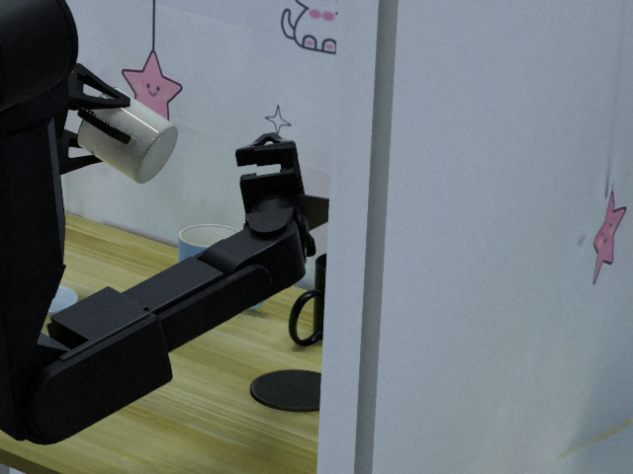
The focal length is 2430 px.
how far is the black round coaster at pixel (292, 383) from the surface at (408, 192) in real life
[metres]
Approximately 0.51 metres.

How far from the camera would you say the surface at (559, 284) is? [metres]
Approximately 2.66 metres.

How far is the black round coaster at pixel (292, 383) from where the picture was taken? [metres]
Approximately 2.83 metres.

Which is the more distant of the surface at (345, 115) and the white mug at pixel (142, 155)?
The white mug at pixel (142, 155).

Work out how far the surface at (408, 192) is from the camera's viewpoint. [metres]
Approximately 2.38 metres.

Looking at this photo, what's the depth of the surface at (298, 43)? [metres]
Approximately 3.05 metres.

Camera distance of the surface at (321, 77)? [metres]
Approximately 3.04 metres.

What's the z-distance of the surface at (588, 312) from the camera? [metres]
Approximately 2.72 metres.

